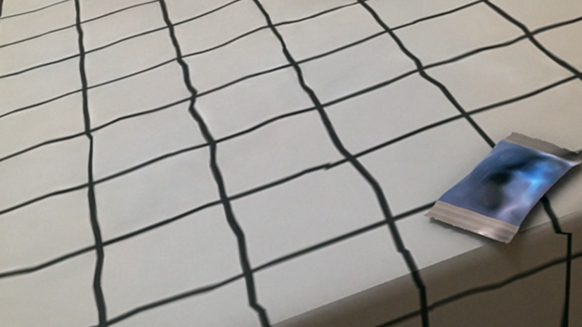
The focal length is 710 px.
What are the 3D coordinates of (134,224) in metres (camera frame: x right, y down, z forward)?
(-0.056, 0.022, 0.257)

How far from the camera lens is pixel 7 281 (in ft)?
0.807

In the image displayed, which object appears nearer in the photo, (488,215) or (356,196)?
(488,215)

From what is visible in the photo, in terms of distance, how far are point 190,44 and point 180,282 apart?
0.523 feet

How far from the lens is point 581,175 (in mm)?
229

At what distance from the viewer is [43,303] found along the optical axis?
0.771 feet

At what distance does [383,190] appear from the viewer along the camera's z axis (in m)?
0.242

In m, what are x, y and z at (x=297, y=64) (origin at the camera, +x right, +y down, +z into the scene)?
(0.003, -0.045, 0.319)

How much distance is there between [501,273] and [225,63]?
0.167 meters

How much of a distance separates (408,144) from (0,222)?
15.6 cm

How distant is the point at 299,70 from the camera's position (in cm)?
31.5

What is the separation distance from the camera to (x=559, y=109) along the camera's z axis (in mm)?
257

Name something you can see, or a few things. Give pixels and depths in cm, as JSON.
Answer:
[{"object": "blue wrapped candy", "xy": [488, 202], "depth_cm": 21.8}]

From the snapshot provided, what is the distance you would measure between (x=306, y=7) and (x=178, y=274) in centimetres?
17.8

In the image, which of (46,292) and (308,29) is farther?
(308,29)

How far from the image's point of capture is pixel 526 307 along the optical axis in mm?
235

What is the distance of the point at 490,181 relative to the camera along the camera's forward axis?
0.724 ft

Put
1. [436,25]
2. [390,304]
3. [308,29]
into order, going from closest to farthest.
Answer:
1. [390,304]
2. [436,25]
3. [308,29]
